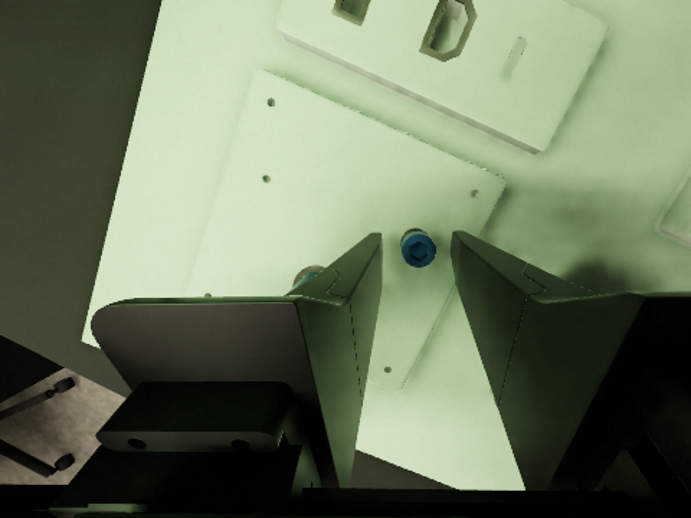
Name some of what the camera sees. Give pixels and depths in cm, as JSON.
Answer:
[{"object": "small blue bolt", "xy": [412, 249], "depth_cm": 10.5}]

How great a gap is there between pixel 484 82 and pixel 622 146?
6.7 centimetres

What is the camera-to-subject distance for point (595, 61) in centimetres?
9.5

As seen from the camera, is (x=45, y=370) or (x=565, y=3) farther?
(x=45, y=370)

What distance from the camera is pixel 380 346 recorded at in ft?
0.439

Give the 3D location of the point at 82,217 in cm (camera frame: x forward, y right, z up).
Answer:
(16.2, -12.6, 2.2)

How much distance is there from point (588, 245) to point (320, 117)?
0.130 m

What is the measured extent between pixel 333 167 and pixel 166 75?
3.25 inches

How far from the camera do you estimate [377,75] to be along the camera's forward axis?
10.5 cm

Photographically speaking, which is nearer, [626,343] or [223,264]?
[626,343]

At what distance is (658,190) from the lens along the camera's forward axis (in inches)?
3.98

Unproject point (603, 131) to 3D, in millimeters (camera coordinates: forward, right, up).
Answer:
(100, 110, 54)

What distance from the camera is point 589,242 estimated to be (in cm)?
11.2

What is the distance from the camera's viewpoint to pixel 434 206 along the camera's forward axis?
0.371 feet

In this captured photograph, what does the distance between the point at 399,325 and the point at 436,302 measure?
0.020 meters

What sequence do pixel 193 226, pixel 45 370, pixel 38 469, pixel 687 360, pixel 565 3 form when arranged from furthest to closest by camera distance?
pixel 38 469 > pixel 45 370 > pixel 193 226 > pixel 565 3 > pixel 687 360

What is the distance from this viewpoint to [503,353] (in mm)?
65

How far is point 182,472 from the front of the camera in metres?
0.042
